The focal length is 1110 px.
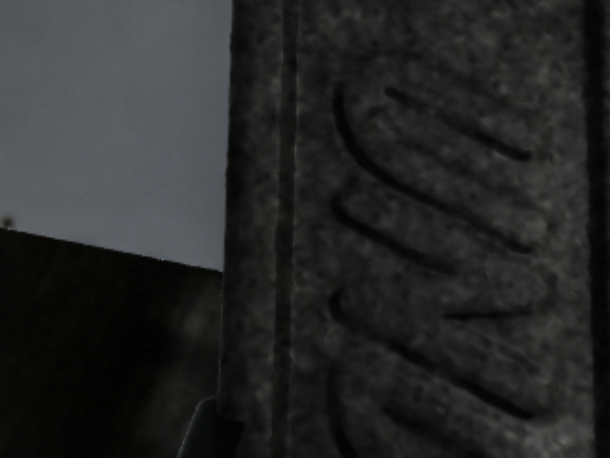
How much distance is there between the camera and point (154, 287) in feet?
3.89

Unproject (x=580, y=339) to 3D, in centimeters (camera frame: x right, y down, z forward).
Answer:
(3.0, 1.2, 12.1)

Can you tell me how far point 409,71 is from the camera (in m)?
0.13

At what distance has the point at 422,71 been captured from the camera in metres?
0.13

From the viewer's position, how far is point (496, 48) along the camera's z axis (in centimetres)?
13.0

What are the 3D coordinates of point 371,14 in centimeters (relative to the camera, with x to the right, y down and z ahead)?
(0.8, -2.5, 13.3)

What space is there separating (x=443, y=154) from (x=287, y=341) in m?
0.03

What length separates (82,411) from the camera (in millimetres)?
1177

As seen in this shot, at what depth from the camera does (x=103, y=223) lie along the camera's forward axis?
8.47 inches

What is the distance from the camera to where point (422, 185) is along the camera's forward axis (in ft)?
0.42

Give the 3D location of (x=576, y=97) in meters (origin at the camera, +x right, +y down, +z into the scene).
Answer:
(0.032, -0.015, 0.128)

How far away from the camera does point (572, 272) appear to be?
123mm

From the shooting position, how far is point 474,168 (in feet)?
0.42
